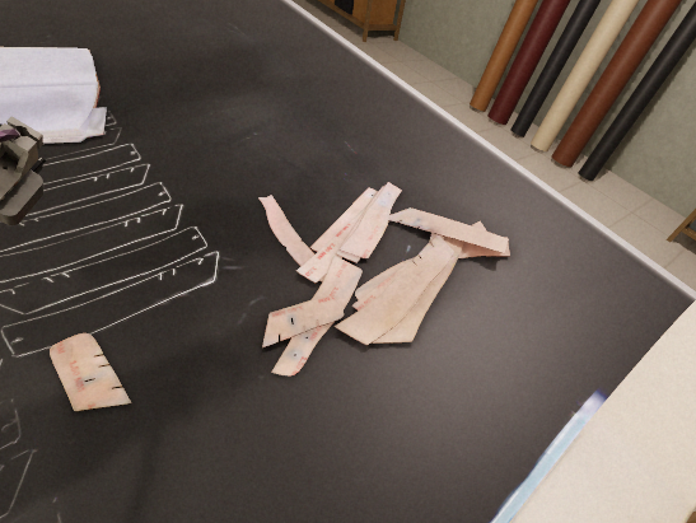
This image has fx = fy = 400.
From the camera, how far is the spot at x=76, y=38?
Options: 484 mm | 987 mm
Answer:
987 mm
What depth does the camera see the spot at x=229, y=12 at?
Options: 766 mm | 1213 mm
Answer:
1213 mm
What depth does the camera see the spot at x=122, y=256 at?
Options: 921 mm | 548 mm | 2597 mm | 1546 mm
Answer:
548 mm
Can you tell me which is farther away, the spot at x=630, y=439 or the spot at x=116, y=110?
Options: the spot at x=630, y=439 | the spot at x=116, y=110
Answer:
the spot at x=116, y=110
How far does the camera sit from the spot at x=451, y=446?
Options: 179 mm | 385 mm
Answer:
385 mm
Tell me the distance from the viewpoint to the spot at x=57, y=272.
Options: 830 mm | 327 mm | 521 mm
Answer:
521 mm
